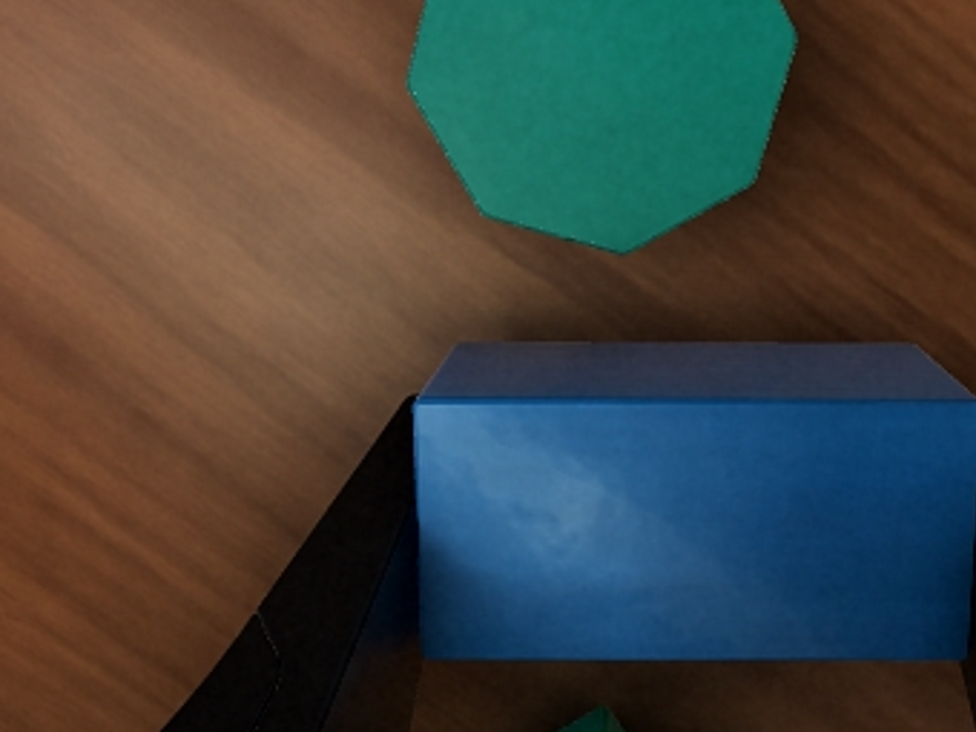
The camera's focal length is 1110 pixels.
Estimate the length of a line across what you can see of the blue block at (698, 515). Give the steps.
Real size ~ 3.8 cm
Edges: (698, 341), (698, 660)
Size in the image = 660 - 341 = 319 px
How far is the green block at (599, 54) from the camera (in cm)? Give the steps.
Real size ~ 3.5 cm
Edges: (425, 5), (777, 105)
Size in the image = sqrt((777 - 425)**2 + (105 - 5)**2) = 366 px
Depth = focal length * real size / size in the image = 1110 * 3.5 / 366 = 10.6 cm
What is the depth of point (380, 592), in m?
0.109
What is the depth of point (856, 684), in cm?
16.2
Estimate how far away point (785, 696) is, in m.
0.162
